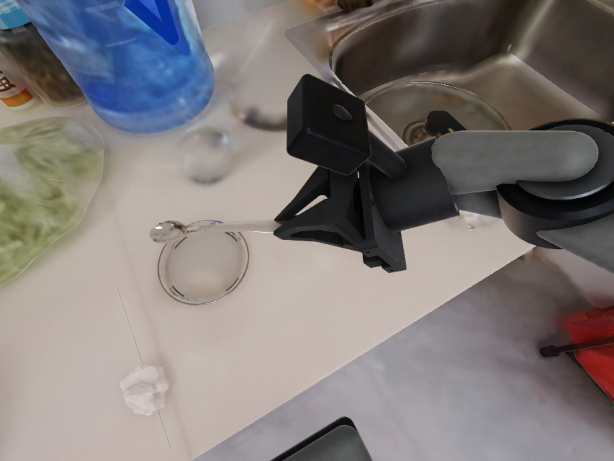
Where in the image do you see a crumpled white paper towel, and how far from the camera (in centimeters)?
(146,400), 25.6 centimeters

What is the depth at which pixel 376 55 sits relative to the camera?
62.3cm

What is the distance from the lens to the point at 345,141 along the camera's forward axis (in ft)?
0.510

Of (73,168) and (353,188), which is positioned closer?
(353,188)

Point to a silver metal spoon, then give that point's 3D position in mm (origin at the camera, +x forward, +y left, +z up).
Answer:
(162, 235), at (294, 140, -4)

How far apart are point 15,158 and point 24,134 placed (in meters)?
0.058

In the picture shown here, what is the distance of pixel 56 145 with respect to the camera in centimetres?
36.8

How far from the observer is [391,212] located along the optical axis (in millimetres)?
212

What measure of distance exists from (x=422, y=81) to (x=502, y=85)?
0.594ft

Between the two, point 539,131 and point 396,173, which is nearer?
point 539,131

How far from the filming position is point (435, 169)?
0.634ft

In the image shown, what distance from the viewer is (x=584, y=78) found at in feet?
2.108

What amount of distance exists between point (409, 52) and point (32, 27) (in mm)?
633

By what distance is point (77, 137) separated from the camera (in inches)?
15.20

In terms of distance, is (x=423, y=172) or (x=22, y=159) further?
(x=22, y=159)

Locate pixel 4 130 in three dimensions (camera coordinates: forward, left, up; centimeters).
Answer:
(36.4, 36.9, 12.2)

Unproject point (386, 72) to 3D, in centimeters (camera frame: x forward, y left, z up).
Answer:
(67.0, -16.9, 33.9)

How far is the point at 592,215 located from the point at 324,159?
12.6 centimetres

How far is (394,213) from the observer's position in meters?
0.212
